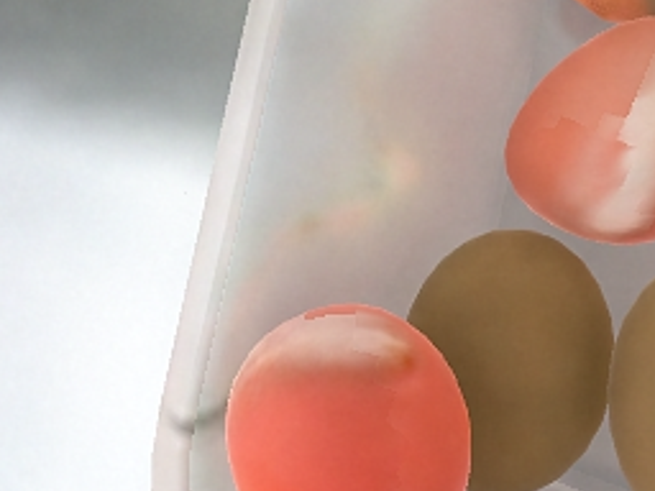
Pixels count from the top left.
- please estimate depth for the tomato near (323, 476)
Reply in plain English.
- 12.0 cm or so.
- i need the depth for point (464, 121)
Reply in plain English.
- Estimated at 18.3 cm.
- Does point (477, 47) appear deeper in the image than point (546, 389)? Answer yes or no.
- yes
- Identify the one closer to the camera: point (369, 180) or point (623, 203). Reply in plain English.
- Point (623, 203) is the nearer one.
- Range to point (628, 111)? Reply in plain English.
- Looks like 13.8 cm.
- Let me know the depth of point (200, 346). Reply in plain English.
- About 14.8 cm.
